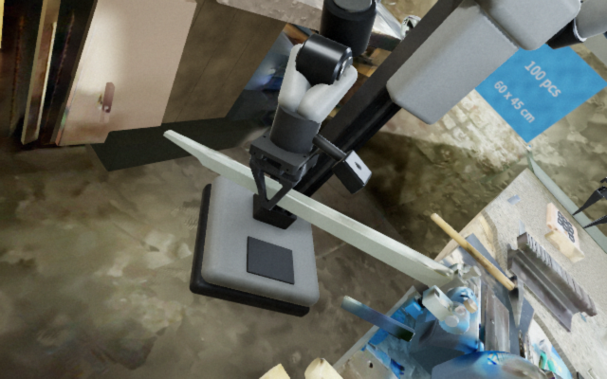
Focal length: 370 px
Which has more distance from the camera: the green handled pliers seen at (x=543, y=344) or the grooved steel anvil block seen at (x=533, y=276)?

The grooved steel anvil block is further.

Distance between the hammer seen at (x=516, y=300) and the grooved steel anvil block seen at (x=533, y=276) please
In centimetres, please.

About 20.0 centimetres, straight-line.

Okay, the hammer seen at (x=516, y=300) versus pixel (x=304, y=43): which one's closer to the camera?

Pixel (x=304, y=43) is nearer.

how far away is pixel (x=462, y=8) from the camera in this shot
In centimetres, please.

Roughly 85.3 centimetres from the viewpoint.

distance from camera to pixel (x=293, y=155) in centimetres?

That's 44.5 centimetres.

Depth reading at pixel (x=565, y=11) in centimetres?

Roughly 78.7 centimetres from the viewpoint.

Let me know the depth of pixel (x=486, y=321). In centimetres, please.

About 50.3 centimetres from the camera.

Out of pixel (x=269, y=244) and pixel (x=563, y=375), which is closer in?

Pixel (x=563, y=375) sits closer.

